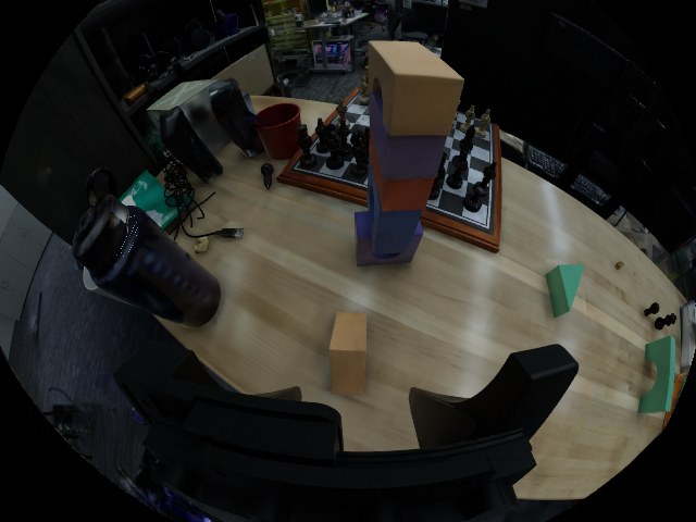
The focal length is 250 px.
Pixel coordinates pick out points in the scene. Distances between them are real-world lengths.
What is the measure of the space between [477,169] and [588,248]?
29.1cm

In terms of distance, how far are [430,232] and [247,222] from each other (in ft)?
0.94

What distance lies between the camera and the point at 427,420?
0.10 meters

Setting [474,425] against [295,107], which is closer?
[474,425]

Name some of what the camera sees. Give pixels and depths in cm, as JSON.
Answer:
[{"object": "arch block", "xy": [415, 71], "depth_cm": 9.1}, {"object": "water bottle", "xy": [183, 286], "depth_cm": 22.9}, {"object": "purple block", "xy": [409, 163], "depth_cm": 14.3}, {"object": "blue block", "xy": [402, 226], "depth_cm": 21.2}, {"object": "rectangular block", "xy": [352, 373], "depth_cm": 24.6}]

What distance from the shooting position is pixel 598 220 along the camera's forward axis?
357 millimetres

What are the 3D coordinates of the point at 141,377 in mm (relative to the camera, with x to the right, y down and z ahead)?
(-48, 27, 39)

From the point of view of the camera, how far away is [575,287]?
0.26 m

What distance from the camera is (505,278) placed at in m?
0.31

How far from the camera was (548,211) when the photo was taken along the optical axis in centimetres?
36.6

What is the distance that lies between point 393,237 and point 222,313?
25.0cm

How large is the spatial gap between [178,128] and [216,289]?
0.26 metres

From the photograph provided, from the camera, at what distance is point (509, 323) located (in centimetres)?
28.4

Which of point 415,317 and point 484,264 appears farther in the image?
point 484,264

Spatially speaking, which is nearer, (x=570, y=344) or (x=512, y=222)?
(x=570, y=344)

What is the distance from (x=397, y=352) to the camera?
0.28 m

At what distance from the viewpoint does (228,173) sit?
16.93 inches

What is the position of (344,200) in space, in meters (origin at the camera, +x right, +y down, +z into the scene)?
(-0.006, -0.095, 0.381)
